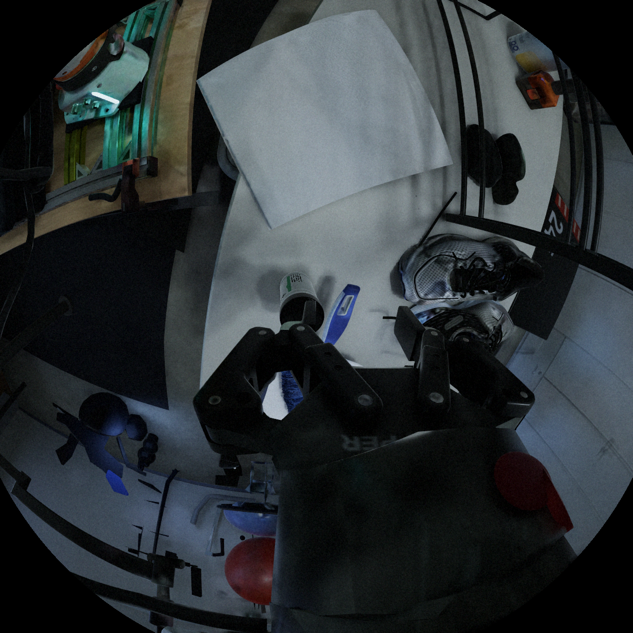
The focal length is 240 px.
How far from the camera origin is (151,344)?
4.227 ft

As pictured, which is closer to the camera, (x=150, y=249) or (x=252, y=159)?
(x=252, y=159)

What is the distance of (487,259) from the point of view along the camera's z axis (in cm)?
30.0

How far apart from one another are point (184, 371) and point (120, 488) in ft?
3.26

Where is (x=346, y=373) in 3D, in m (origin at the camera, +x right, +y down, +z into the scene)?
(0.011, 0.020, 0.084)

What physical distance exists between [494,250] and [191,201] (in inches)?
43.95

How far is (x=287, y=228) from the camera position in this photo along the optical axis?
0.32 m

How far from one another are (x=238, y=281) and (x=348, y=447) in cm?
31.8

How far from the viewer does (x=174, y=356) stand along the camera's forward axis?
1.35 m

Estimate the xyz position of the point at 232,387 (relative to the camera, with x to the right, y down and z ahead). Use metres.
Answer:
(-0.030, 0.025, 0.080)

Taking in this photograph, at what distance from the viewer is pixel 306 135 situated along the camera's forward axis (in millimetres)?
262

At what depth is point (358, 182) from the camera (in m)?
0.30

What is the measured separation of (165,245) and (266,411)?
1.06 m

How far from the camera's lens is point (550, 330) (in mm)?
1064

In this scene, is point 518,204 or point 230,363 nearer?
point 230,363

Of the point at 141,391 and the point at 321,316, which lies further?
the point at 141,391

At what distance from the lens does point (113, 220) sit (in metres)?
0.86
